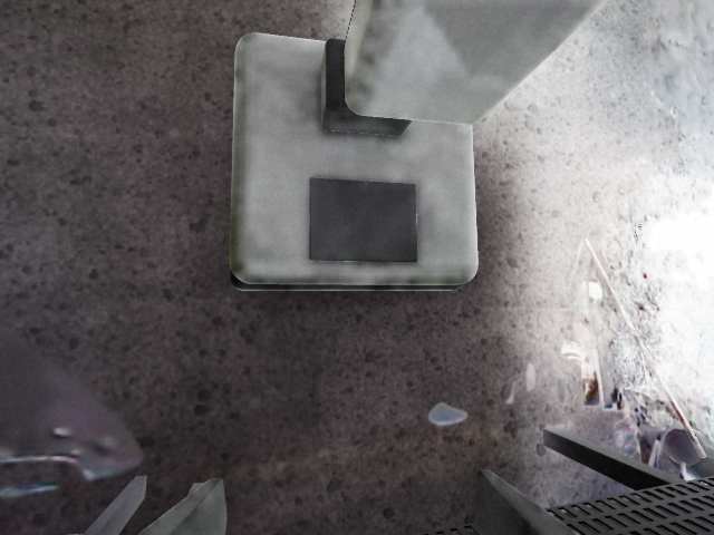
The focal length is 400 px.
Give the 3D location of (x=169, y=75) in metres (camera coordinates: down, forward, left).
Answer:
(-0.425, 0.883, 0.415)

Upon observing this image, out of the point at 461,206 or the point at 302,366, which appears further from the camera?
the point at 302,366

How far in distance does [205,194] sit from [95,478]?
1.966 feet

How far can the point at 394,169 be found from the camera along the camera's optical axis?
0.752m

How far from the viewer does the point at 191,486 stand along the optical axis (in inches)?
31.49

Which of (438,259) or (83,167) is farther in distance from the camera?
(83,167)

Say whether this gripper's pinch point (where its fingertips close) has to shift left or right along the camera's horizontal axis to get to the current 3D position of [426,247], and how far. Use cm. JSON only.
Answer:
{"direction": "right", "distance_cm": 13.2}

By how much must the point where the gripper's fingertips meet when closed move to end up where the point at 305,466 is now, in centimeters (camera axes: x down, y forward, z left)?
(36.3, 74.3, 10.8)

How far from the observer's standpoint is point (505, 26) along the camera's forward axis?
306mm

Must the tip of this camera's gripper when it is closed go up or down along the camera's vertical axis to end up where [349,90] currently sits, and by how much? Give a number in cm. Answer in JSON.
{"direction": "up", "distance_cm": 24.3}

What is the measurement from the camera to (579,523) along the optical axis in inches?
20.36

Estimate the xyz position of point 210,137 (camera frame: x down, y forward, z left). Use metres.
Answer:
(-0.288, 0.886, 0.325)

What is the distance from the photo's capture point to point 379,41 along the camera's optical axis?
12.87 inches

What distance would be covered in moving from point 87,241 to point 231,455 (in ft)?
1.722

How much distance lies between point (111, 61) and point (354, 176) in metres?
0.604

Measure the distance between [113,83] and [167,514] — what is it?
3.329 ft

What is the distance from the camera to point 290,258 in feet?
2.280

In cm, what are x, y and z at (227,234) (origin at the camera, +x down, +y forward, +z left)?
(-7.2, 86.9, 28.2)

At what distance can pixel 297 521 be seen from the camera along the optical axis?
0.831 m

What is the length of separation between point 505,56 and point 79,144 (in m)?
0.853

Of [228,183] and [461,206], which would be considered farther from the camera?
[228,183]

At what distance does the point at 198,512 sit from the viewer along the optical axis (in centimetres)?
8.4

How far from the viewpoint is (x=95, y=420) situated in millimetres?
777

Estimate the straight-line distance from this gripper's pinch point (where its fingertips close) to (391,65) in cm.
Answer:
34.6

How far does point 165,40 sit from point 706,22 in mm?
1547
